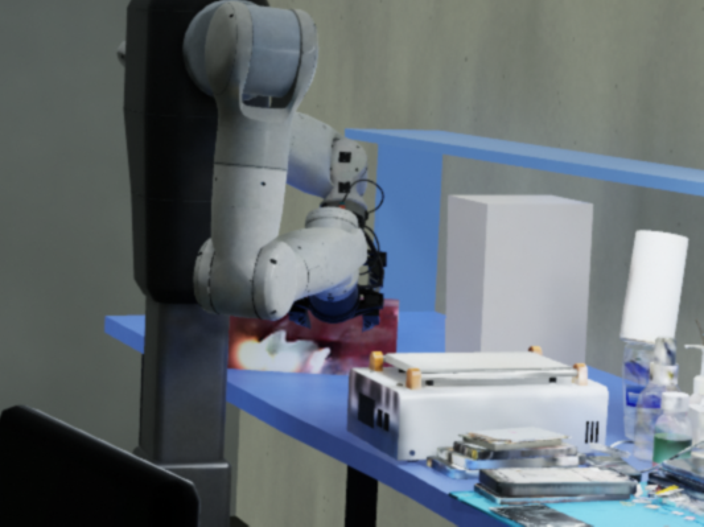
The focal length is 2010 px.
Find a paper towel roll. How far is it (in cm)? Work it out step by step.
Position in the image: (649, 288)
Endpoints: (646, 343), (661, 232)
Apparent size = √((661 - 646)² + (343 - 232)²) = 112 px
Real size ≈ 14.8 cm
Depth = focal length × real size / apparent size = 2010 × 14.8 / 112 = 265.6 cm
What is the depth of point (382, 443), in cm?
252.9
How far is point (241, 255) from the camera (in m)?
2.490
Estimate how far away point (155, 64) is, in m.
2.601
